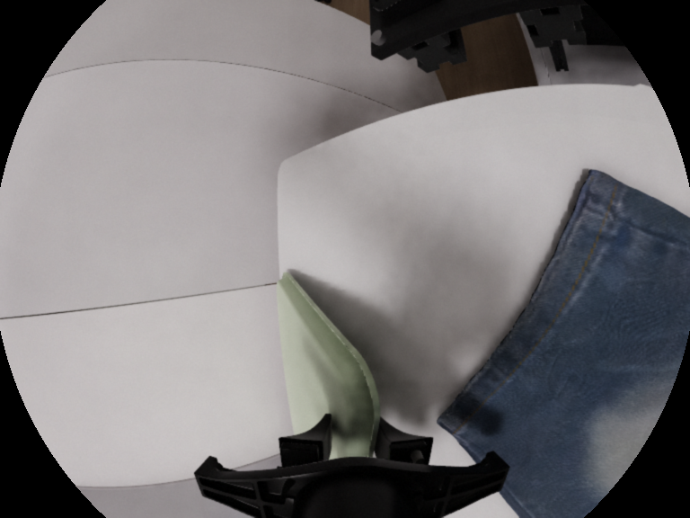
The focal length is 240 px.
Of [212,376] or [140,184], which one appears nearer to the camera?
[140,184]

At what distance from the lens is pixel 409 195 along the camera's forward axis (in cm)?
16.0

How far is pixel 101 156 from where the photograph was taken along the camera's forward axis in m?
0.21

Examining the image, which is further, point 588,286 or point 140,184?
point 140,184

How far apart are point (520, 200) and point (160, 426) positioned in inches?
22.80

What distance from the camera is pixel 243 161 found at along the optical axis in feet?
1.16

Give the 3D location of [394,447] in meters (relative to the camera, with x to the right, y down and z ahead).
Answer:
(0.025, 0.095, 0.095)

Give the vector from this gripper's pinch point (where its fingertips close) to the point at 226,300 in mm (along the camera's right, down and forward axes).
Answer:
(-204, -63, 211)

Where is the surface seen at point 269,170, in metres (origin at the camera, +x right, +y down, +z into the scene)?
(-0.130, -0.152, 0.383)

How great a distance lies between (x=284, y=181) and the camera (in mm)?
321

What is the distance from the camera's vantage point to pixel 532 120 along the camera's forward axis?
3.32 inches

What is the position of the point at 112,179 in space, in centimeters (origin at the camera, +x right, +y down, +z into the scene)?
(-34.5, -11.8, 22.8)

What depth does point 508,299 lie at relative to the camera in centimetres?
11.1

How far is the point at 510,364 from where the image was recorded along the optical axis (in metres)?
0.10

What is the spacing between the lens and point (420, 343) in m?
0.16

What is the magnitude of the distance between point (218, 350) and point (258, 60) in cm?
53.0

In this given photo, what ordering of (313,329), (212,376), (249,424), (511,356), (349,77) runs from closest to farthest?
(511,356), (313,329), (212,376), (249,424), (349,77)

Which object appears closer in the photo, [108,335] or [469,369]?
[469,369]

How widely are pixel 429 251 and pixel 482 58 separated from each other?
3.178ft

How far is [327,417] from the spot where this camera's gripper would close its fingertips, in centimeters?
2.8

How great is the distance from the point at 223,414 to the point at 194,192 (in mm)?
401

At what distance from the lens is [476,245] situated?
12.5cm

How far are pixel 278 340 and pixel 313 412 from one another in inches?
9.29

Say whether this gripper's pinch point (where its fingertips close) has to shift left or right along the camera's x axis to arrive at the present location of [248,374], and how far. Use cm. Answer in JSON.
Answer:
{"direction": "left", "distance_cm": 18.5}

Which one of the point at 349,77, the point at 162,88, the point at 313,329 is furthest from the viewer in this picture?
the point at 349,77

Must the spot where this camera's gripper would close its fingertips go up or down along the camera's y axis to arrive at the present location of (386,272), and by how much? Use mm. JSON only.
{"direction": "up", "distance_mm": 122}

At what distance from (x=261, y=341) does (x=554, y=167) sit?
1.508 ft
